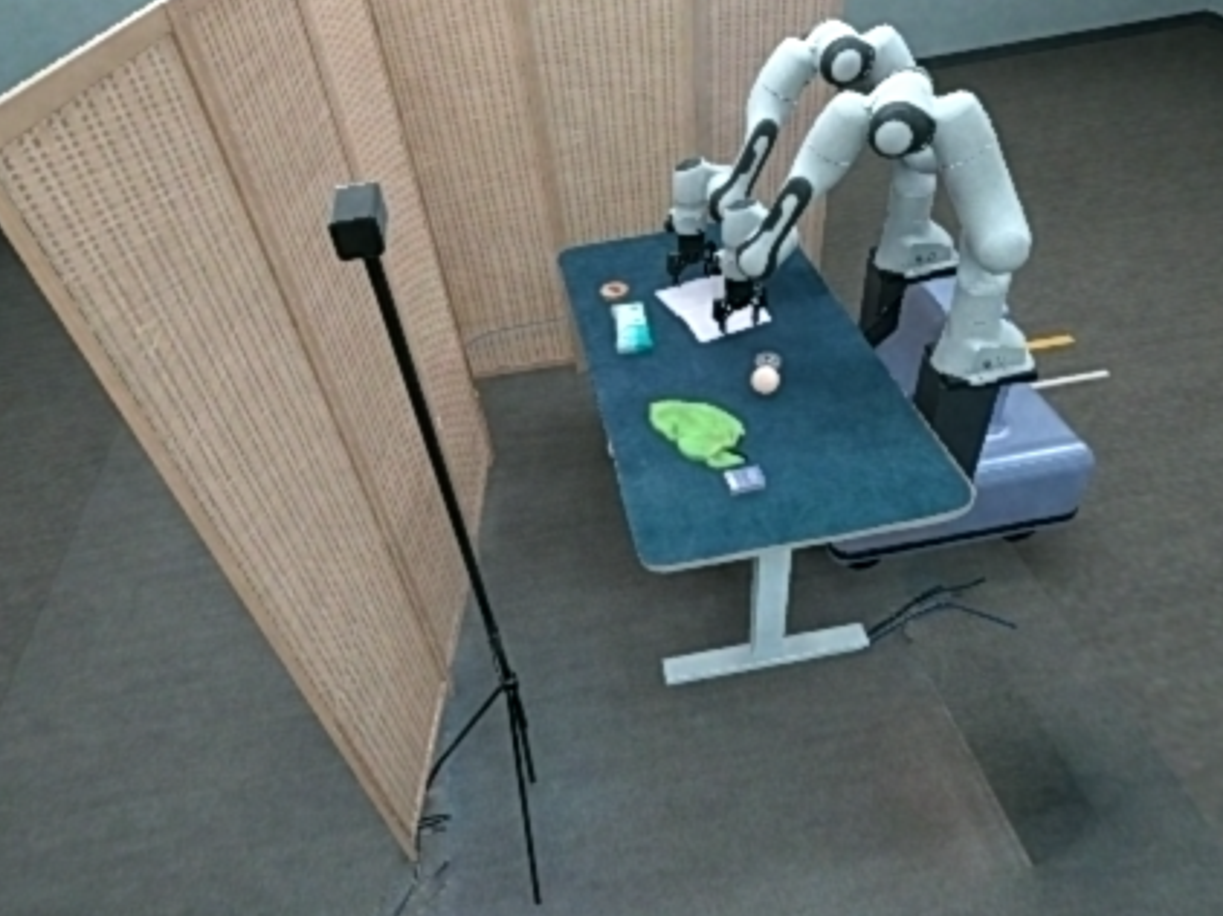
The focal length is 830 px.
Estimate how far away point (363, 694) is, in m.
1.744
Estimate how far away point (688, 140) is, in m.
2.802
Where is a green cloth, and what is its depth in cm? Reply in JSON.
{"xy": [714, 439], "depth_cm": 186.5}
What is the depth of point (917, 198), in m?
2.145
